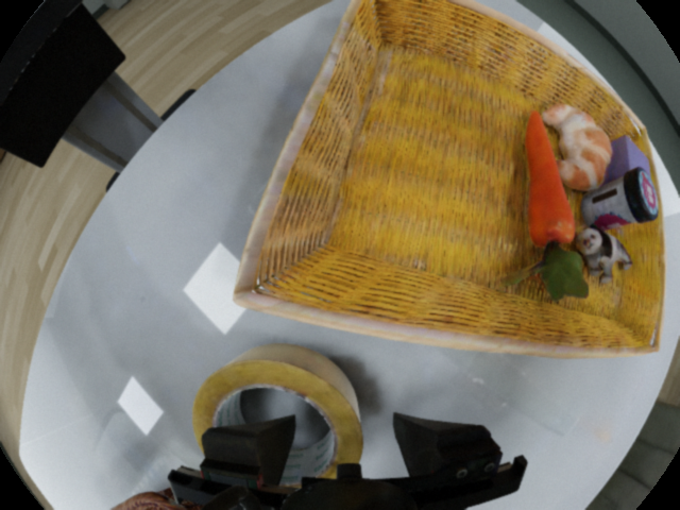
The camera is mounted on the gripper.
estimated depth of the orange carrot at column 544, row 189 = 16.7 cm
distance from the orange carrot at column 544, row 189 to the croissant at column 588, row 148 = 9.6 cm
the croissant at column 588, row 148 distance from lens = 16.9 cm
the spot at column 415, row 298 range from camera = 15.8 cm
camera-to-spot at column 373, row 47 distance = 20.1 cm
